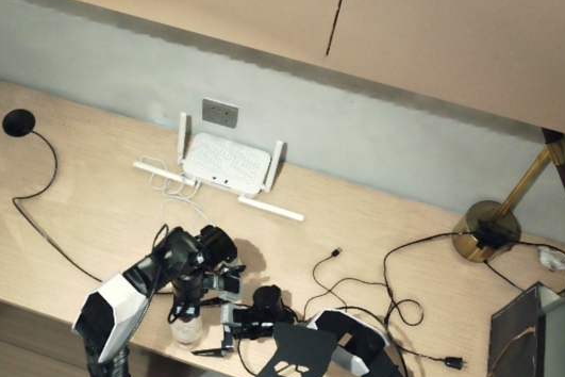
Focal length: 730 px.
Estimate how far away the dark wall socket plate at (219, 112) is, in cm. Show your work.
True size: about 8.7 cm
Edges: (202, 108), (237, 118)
Size in the image = sqrt((237 - 202)^2 + (118 - 108)^2) = 36 px
Distance from the camera = focal length * true size / size in the image = 730 * 8.7 / 36 = 176.4 cm
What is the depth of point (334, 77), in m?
1.463
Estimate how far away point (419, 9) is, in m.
0.840
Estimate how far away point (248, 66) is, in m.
1.525
